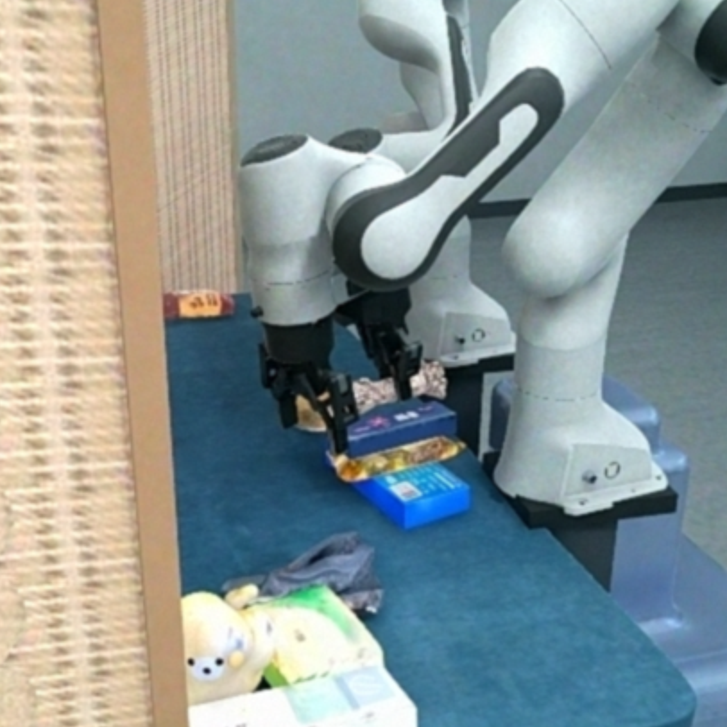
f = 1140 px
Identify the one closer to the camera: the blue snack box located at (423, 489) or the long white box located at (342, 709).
The long white box
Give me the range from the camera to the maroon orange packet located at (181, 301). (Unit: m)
2.12 m
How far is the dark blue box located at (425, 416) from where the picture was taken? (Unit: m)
1.50 m
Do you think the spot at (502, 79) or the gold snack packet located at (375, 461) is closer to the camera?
The spot at (502, 79)
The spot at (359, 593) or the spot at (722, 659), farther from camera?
The spot at (722, 659)
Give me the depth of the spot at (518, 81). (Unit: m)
1.04 m
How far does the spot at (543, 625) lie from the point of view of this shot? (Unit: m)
1.24 m
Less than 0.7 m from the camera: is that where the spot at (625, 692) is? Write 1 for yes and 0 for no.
0
